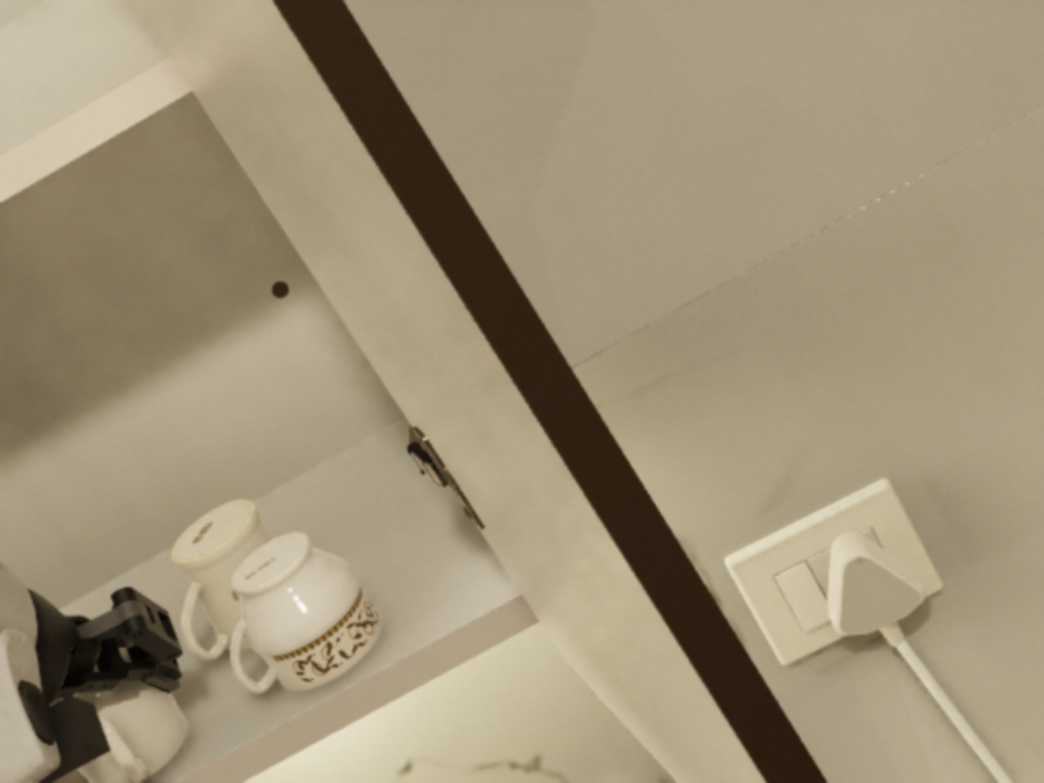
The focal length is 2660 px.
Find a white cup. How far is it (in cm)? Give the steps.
Location: (302, 592)
Opposite edges: (254, 551), (329, 681)
Size in pixels = √((329 - 254)² + (681 - 551)²) = 150 px
True size ≈ 8.2 cm
Depth = focal length × true size / size in pixels = 2660 × 8.2 / 150 = 145.4 cm
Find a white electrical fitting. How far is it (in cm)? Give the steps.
Location: (867, 571)
Opposite edges: (760, 627), (923, 545)
Size in pixels = √((923 - 760)² + (627 - 545)²) = 182 px
True size ≈ 11.6 cm
Depth = focal length × true size / size in pixels = 2660 × 11.6 / 182 = 169.5 cm
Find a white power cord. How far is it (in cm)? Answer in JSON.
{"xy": [981, 751], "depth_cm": 173.6}
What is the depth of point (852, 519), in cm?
167.8
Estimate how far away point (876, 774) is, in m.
1.765
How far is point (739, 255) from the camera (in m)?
1.612
